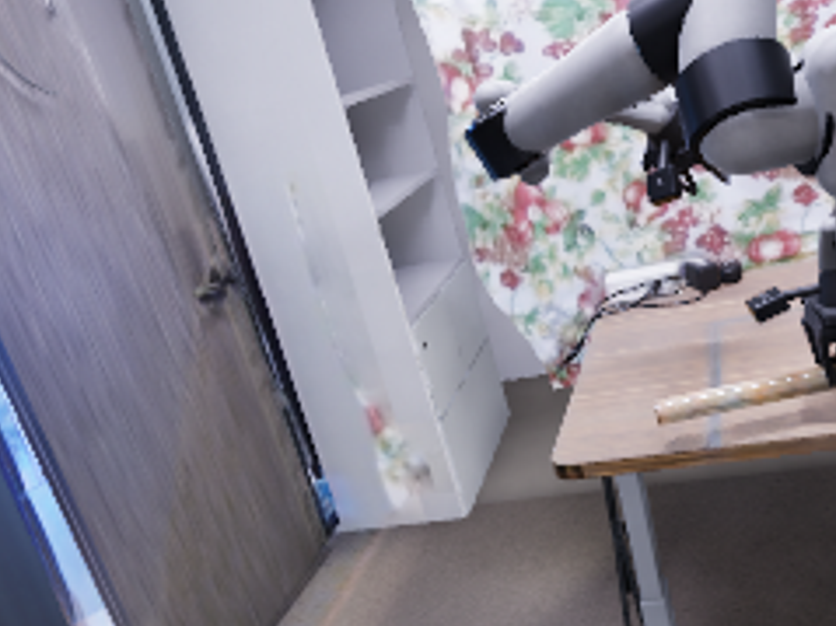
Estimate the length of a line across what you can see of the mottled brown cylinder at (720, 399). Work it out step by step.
Actual span ≈ 20.8 cm
Endpoints: (658, 413), (825, 378)
Span in the image = √((825 − 658)² + (413 − 378)²) = 171 px
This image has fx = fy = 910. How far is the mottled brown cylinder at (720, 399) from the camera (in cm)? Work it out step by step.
Depth = focal length × actual span ÷ span in the image = 910 × 20.8 ÷ 171 = 110.7 cm
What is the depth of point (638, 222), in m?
1.786
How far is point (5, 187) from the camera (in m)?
1.938
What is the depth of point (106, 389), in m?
2.153
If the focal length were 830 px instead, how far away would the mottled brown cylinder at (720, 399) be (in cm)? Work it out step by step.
Depth = focal length × actual span ÷ span in the image = 830 × 20.8 ÷ 171 = 101.0 cm
